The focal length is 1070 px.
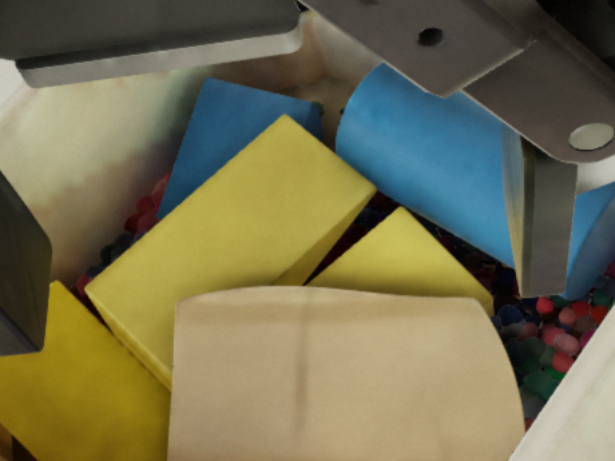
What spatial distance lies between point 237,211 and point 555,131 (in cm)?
11.9

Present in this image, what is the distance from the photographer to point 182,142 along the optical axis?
0.839 feet

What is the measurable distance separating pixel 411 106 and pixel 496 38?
0.12m

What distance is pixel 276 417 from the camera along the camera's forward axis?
20.7 cm

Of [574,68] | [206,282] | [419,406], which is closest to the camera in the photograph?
[574,68]

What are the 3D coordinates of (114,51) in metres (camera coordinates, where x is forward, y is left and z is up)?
(0.112, 0.020, 0.018)

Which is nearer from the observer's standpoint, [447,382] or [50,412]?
[447,382]

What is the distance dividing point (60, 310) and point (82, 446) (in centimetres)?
3.0

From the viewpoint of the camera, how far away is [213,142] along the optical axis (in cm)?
25.3

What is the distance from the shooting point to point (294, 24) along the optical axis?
110mm

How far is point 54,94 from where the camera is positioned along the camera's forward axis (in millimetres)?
225

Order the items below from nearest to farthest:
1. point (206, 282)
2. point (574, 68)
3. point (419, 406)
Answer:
point (574, 68)
point (419, 406)
point (206, 282)

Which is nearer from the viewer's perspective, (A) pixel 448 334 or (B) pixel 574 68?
(B) pixel 574 68

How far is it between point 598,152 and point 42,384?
0.14m

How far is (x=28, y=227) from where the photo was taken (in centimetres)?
17.3

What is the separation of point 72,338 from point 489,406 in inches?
3.56

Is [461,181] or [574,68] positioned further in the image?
[461,181]

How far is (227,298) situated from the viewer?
0.696ft

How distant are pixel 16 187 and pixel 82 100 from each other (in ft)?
0.08

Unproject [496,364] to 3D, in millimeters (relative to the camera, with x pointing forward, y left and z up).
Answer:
(207, -37, -26)

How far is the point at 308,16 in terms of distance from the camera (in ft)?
0.37

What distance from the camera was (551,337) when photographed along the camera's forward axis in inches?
8.64

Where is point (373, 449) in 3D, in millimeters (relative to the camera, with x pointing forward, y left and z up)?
(204, -13, -42)
